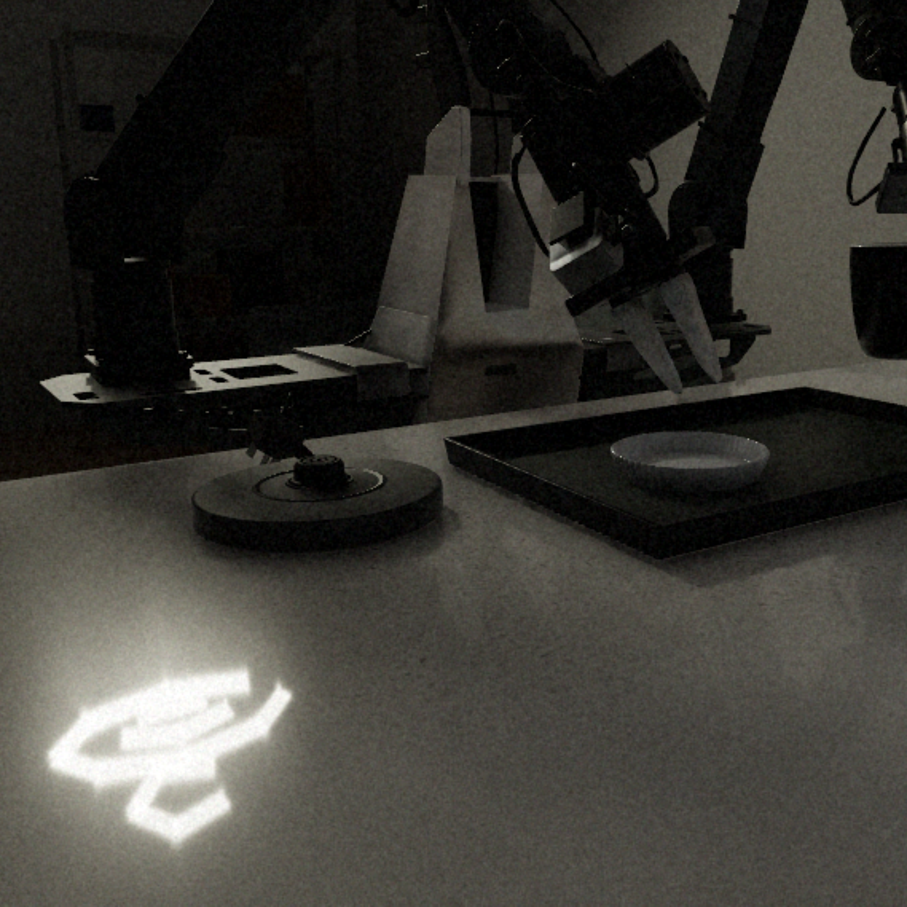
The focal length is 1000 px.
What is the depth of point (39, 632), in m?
0.42
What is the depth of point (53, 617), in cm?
43.8
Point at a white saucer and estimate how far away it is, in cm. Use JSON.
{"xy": [706, 463], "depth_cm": 66.4}
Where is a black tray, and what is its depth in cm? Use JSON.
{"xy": [828, 459], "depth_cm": 68.5}
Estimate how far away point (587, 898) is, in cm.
25.9
